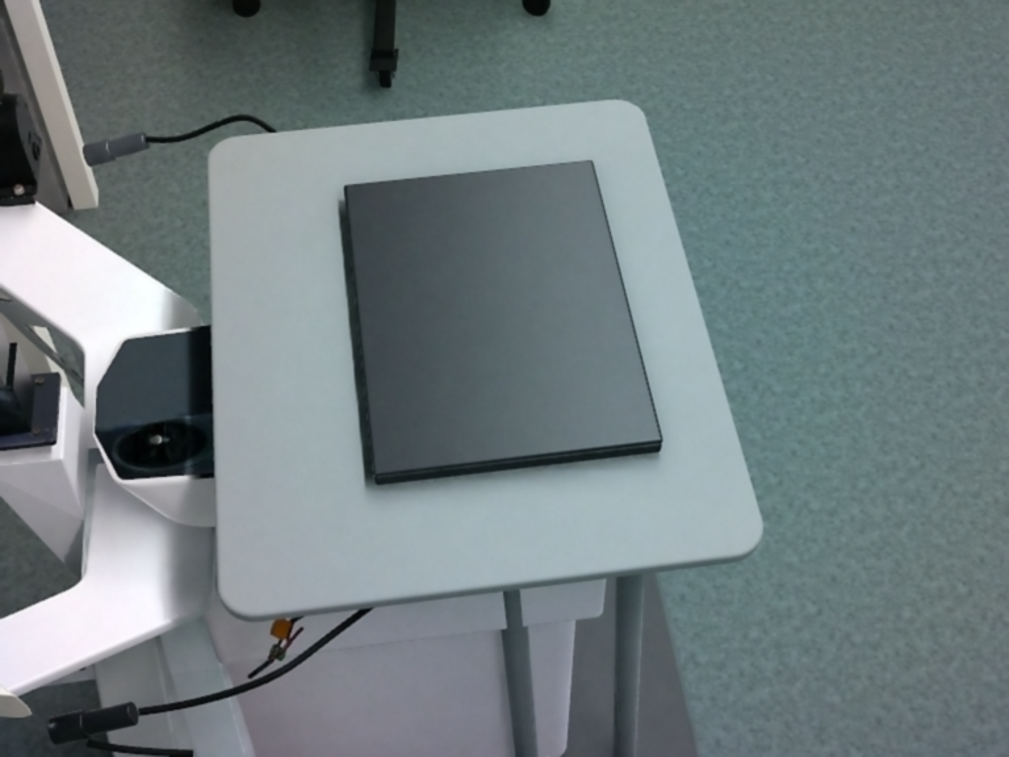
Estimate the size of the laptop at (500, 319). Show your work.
Physical size ≈ 22.9 cm
Endpoints: (358, 335), (629, 305)
Size in pixels = √((629 − 358)² + (335 − 305)²) = 273 px
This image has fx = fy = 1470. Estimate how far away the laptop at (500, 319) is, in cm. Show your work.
Depth = focal length × physical size / size in pixels = 1470 × 22.9 / 273 = 123.3 cm
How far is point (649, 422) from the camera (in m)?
1.169
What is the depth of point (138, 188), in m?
2.505
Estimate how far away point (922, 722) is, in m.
1.906
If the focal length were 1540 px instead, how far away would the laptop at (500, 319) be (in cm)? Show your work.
Depth = focal length × physical size / size in pixels = 1540 × 22.9 / 273 = 129.2 cm
